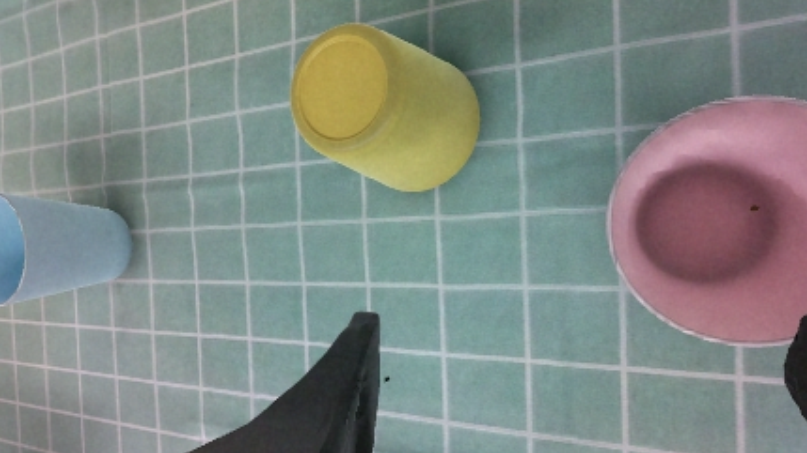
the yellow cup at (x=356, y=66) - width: 0.06 meters
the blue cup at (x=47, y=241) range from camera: 0.31 meters
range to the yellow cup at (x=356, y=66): 0.20 meters
